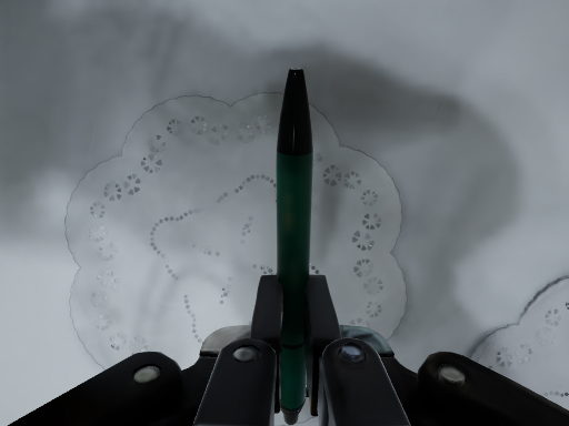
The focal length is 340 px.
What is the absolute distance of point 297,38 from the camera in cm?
25.1

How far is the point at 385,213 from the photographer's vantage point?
9.73 inches

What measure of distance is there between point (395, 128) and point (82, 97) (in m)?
0.231

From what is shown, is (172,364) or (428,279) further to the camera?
(428,279)

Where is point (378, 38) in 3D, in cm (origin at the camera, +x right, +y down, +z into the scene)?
(7.0, -13.1, 25.2)

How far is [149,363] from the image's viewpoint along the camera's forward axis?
67 millimetres

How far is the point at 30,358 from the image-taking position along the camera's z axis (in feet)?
0.796

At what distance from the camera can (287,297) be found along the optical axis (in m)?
0.107

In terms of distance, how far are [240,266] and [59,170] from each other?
0.490 ft

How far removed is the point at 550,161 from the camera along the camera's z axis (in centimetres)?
25.2

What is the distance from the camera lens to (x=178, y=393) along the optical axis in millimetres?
65

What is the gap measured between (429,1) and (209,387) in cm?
29.7

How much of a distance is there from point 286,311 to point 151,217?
0.552 ft

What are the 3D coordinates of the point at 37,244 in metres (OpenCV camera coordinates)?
(-0.179, 0.023, 0.245)

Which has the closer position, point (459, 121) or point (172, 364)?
point (172, 364)

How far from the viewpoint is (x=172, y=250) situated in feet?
0.802
